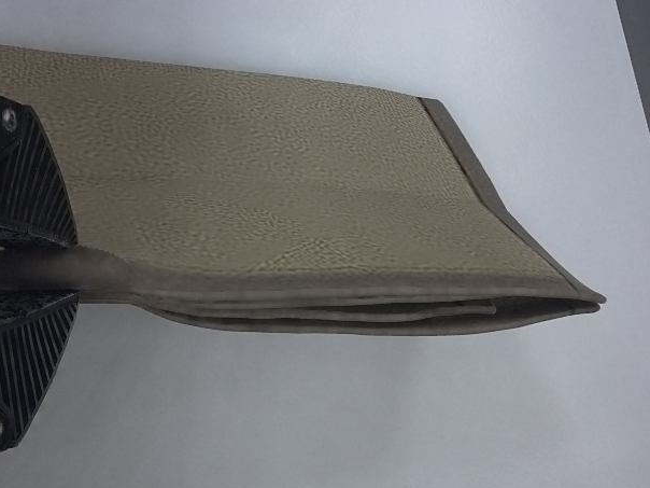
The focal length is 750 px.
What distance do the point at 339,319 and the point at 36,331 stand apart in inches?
4.15

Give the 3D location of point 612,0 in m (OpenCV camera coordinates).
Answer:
(0.189, -0.159, 0.493)

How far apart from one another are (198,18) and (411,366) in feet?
0.651

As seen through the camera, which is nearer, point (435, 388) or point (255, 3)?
point (435, 388)

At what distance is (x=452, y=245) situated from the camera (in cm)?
28.8

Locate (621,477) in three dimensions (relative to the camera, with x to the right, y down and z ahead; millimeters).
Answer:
(152, 119, 386)

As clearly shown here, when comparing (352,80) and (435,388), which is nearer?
(435,388)

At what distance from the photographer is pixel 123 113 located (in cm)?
30.2

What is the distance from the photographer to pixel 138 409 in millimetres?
301

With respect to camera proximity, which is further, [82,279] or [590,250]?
[590,250]

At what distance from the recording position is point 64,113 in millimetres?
290

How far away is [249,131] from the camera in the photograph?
0.318 meters

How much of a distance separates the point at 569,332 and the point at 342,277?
201 millimetres

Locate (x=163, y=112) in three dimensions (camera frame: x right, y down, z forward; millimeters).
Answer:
(-68, -55, 310)

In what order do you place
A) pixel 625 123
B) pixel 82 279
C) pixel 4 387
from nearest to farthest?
pixel 4 387 → pixel 82 279 → pixel 625 123

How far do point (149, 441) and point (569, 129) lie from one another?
0.298m

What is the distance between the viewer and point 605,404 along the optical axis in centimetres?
39.5

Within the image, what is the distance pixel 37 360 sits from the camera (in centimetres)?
16.9

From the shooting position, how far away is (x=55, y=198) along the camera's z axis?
0.177 metres

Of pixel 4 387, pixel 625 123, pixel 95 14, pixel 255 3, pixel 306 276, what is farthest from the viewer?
pixel 625 123

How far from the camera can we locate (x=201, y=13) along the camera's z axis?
36.7 centimetres

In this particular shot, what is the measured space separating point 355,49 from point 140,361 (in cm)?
20.0
